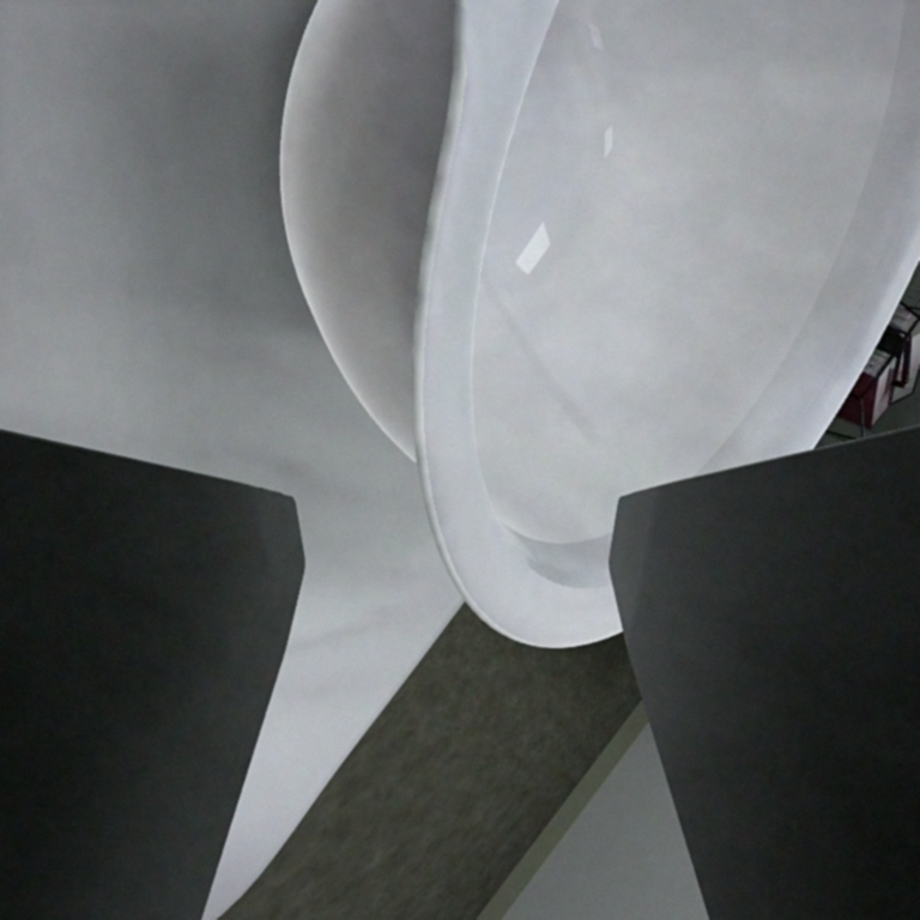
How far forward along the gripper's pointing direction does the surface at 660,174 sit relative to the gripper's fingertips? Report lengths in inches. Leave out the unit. 8.3
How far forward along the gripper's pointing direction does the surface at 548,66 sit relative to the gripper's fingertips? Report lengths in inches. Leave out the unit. 8.5
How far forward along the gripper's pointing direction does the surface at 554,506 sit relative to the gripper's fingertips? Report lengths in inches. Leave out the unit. 4.1
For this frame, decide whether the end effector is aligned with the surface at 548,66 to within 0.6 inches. No
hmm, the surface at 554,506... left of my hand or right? right
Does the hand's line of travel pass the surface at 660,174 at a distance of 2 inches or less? No
